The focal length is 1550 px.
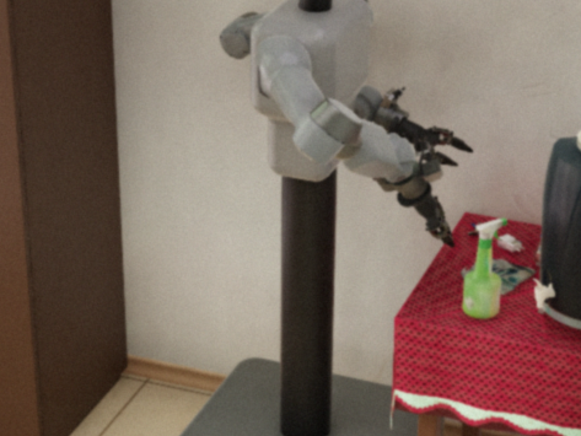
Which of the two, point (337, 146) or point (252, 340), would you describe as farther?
point (252, 340)

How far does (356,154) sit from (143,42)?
122.9cm

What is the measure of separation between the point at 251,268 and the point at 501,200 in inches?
30.33

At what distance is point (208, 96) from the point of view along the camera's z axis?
13.540ft

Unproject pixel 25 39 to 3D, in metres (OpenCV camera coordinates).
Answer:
(-0.633, -0.425, 3.691)

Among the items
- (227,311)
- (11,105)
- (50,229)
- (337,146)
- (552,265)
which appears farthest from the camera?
(227,311)

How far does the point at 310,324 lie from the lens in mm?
3721

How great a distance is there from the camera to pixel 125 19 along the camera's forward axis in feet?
13.49

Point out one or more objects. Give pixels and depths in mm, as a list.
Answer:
- green spray bottle (483,283): 3418 mm

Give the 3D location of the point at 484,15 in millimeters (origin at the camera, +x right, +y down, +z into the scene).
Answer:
(471, -492, 3747)

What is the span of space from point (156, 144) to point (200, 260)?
36.4 centimetres

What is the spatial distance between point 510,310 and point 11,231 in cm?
126.1

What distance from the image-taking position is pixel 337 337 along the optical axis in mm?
4319

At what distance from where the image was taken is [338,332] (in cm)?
431.0

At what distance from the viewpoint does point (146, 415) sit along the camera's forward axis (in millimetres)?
4435

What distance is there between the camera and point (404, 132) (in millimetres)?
3718

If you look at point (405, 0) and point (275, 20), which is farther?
point (405, 0)

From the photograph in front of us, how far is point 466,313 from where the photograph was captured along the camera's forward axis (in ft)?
11.39
